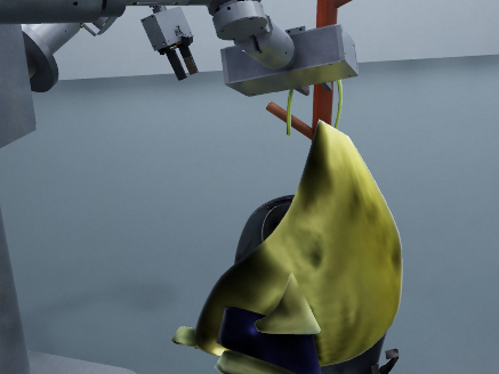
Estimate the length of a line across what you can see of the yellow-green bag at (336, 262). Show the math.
Physical span ≈ 23.4 cm
Endpoints: (278, 225), (400, 303)
Span in the image = √((400 − 278)² + (303 − 225)²) = 145 px
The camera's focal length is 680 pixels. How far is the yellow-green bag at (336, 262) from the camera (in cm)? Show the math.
Depth = focal length × physical span ÷ span in the image = 680 × 23.4 ÷ 145 = 109.7 cm
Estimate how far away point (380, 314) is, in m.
1.083
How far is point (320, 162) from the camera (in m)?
1.001
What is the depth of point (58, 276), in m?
2.480
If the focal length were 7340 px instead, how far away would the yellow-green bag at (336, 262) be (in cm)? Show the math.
Depth = focal length × physical span ÷ span in the image = 7340 × 23.4 ÷ 145 = 1184.5 cm
